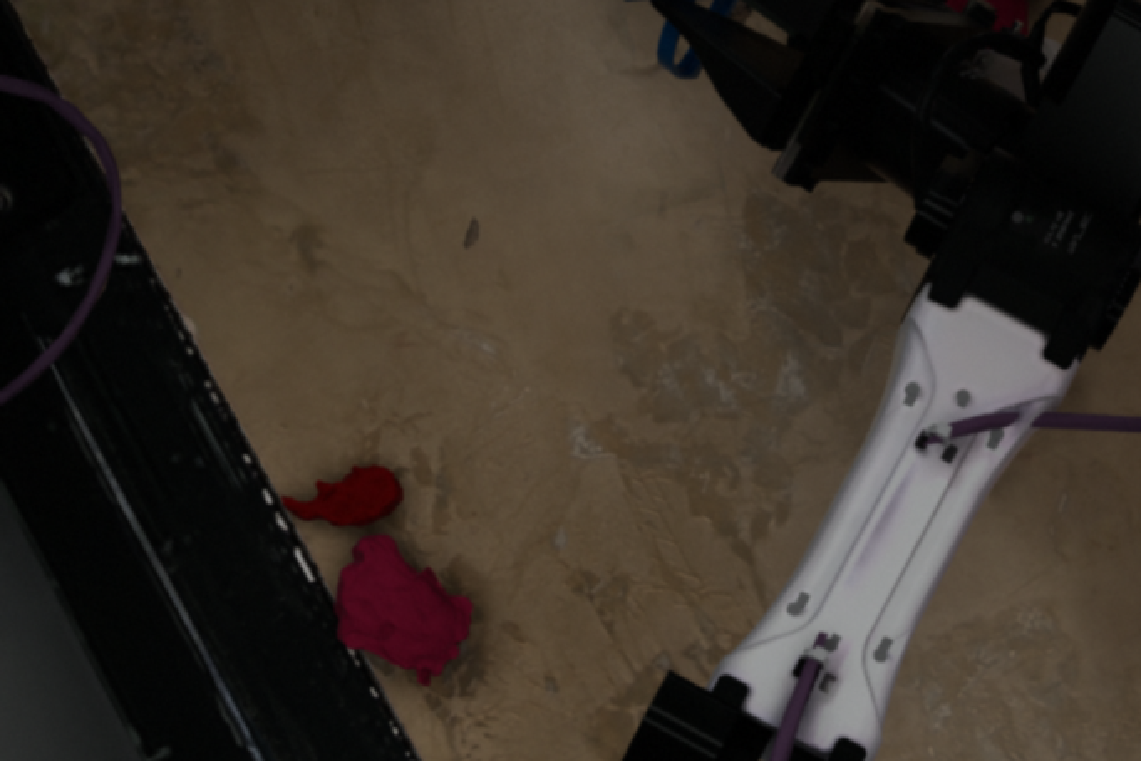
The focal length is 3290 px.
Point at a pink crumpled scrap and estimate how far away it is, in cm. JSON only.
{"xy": [369, 604], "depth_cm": 152.6}
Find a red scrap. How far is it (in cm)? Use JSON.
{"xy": [351, 495], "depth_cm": 154.0}
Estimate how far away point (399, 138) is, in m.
1.553
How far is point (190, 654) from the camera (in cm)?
154.6
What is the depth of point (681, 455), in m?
1.544
